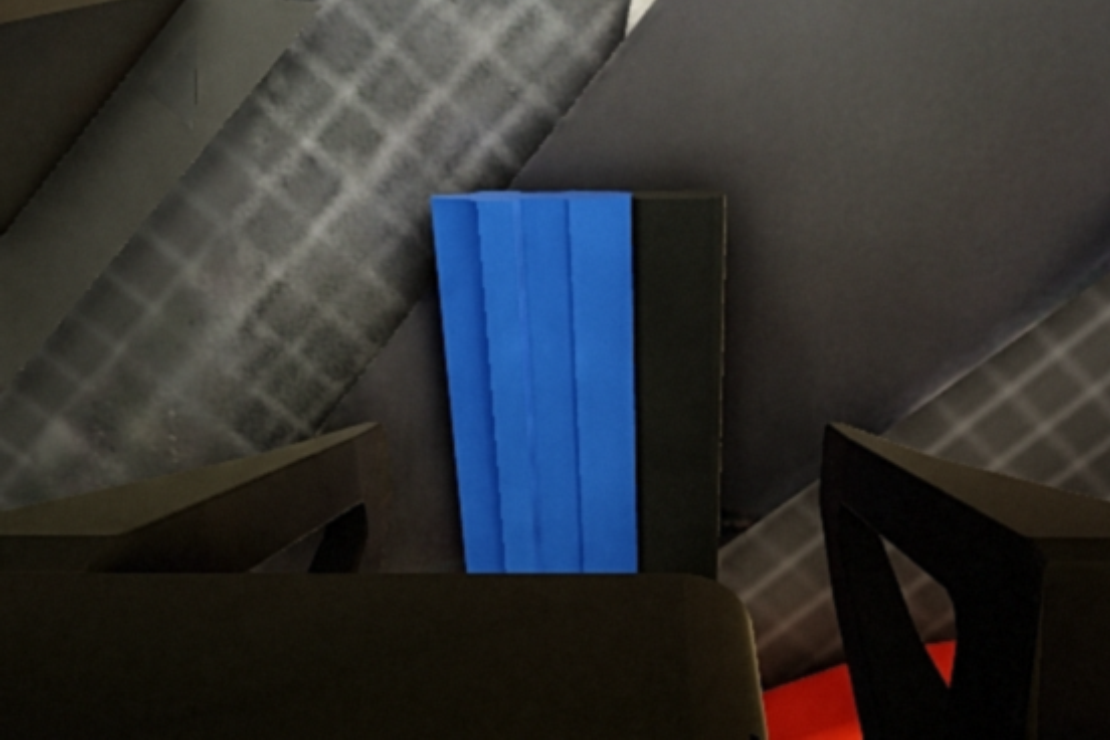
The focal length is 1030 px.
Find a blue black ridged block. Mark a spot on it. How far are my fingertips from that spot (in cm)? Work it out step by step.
Where the fingertips would meet: at (605, 460), depth ~ 16.2 cm
Blue black ridged block: at (610, 368), depth ~ 15.8 cm
Forward = object depth - fingertip depth = 15.8 - 16.2 = -0.4 cm
Right of the fingertips ~ 0.1 cm
Down from the fingertips ~ -1.4 cm
Distance = sqrt(forward**2 + right**2 + down**2) = sqrt((-0.4)**2 + 0.1**2 + (-1.4)**2) = 1.5 cm
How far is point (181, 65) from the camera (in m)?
0.145
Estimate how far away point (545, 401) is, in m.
0.160
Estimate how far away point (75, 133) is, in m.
0.146
